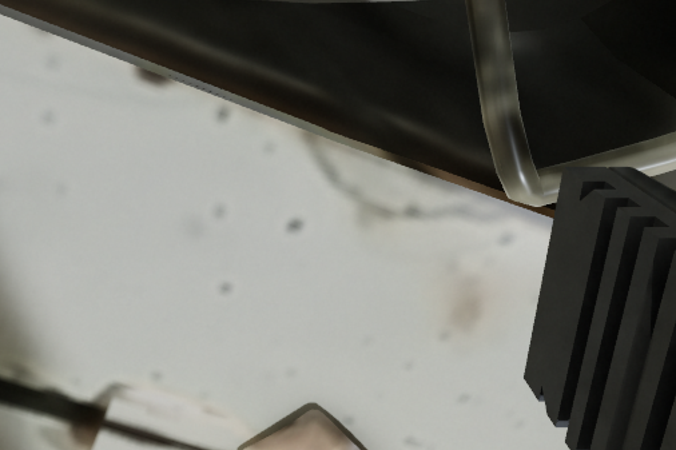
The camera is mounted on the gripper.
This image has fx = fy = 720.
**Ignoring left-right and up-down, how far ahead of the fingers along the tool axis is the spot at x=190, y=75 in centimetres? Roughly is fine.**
9

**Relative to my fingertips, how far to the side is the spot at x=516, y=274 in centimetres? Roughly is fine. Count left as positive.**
-7

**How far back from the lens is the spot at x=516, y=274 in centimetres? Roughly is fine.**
16

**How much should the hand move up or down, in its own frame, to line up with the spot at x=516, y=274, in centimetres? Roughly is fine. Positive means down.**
4

